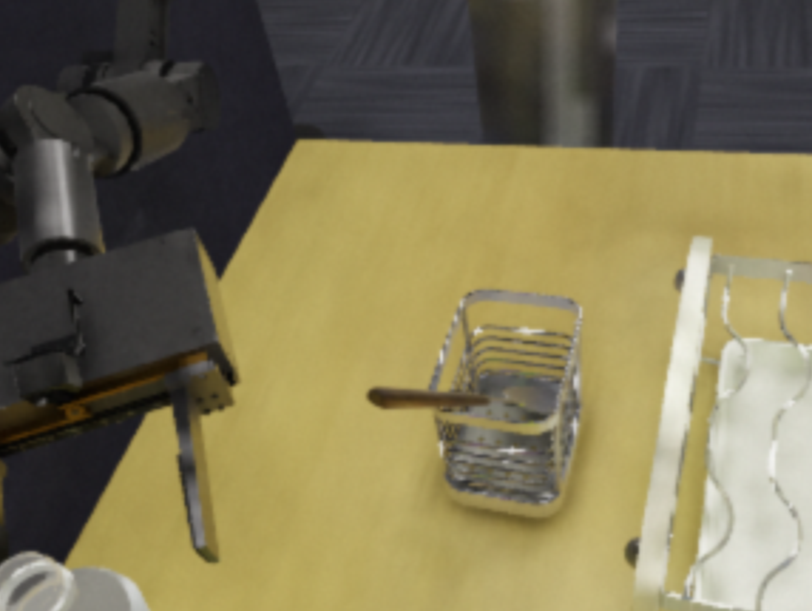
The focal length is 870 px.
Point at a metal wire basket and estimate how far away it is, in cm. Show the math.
Location: (523, 444)
Edges: (505, 289), (505, 510)
Span in pixels = 510 - 289 = 221 px
Actual span ≈ 13.9 cm
Depth = focal length * actual span / span in pixels = 870 * 13.9 / 221 = 54.7 cm
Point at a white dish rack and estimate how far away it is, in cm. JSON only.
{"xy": [662, 510], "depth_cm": 42.2}
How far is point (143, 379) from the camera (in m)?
0.448
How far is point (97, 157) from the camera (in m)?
0.653
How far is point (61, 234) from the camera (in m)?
0.498
